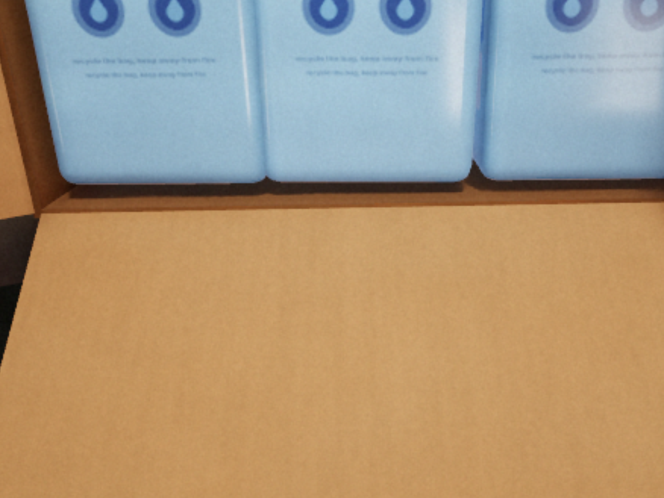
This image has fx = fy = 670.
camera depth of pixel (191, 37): 248mm
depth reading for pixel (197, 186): 292mm
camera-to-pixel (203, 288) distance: 248mm
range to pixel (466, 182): 285mm
